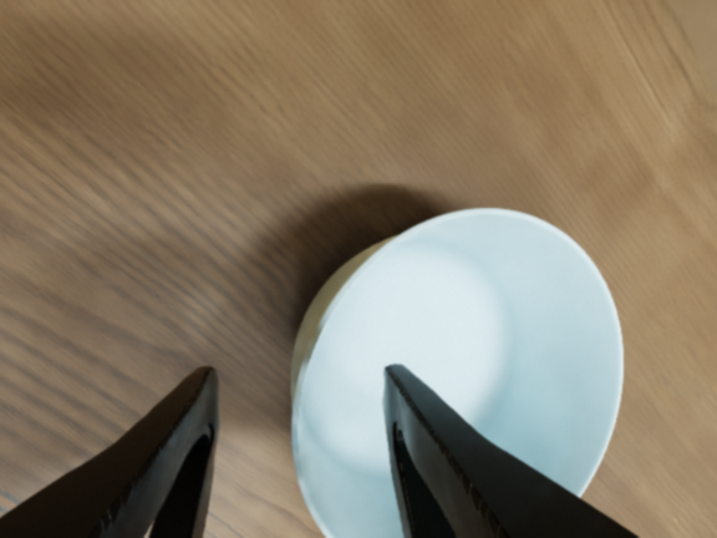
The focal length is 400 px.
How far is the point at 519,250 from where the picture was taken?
5.82 inches

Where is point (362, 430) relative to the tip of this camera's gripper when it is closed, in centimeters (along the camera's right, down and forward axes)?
(1.5, 3.7, 6.5)

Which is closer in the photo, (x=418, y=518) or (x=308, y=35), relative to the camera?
(x=418, y=518)

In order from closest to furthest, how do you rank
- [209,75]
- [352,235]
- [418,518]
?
[418,518] < [209,75] < [352,235]

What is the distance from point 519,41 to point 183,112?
0.142 m

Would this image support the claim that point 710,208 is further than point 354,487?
Yes

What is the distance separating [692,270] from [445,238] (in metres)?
0.169

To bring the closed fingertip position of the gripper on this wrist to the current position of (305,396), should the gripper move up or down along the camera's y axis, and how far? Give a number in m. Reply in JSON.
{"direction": "down", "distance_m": 0.019}

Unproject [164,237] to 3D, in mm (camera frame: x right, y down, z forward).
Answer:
(-67, -11, 128)

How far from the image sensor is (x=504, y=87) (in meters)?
0.176

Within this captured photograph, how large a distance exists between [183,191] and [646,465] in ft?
0.916

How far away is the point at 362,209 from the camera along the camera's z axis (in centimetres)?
15.6

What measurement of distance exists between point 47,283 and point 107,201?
0.032m

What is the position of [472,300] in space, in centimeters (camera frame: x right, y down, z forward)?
(4.7, 1.4, 17.7)

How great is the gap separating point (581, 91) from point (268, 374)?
186 millimetres

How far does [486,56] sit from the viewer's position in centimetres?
17.1

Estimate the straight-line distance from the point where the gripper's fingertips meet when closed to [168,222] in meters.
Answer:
0.074

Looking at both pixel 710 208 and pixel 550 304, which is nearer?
pixel 550 304

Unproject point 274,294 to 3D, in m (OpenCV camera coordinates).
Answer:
(-0.032, 0.010, 0.146)

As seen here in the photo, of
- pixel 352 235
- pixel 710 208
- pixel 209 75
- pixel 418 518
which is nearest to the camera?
pixel 418 518

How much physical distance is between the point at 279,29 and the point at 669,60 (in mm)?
193

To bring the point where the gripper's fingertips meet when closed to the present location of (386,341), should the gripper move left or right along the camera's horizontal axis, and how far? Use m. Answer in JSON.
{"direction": "right", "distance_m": 0.025}

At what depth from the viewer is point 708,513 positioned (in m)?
0.268

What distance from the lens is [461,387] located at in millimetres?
180

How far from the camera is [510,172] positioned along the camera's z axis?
18.2cm

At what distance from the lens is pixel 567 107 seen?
191 mm

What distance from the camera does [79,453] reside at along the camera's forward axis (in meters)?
0.124
